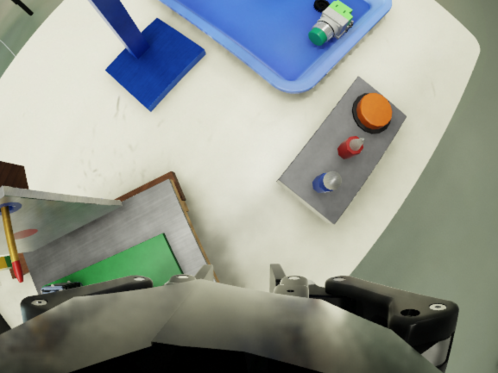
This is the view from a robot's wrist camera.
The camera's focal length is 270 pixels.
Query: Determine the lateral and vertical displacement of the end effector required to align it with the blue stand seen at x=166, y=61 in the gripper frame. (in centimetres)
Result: 9.4 to the left / 20.9 up
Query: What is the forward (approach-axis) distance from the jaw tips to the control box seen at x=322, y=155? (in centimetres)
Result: 9.5
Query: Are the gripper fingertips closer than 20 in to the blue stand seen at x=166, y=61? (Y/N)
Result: Y.
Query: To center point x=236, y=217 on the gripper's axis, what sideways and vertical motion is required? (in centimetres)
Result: 0.9 to the left / 3.1 up
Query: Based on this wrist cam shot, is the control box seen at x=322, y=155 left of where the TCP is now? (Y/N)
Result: N.
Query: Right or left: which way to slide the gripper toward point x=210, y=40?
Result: left
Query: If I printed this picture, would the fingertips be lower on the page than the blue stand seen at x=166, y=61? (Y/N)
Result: Y.
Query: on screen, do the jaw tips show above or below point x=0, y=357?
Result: Above.
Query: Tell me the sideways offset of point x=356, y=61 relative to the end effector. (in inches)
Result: 5.3 to the right
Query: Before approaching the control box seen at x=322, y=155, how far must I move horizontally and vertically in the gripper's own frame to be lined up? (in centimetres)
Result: 7.5 to the right / 9.1 up
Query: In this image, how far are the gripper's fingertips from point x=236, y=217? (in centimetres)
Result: 13.1
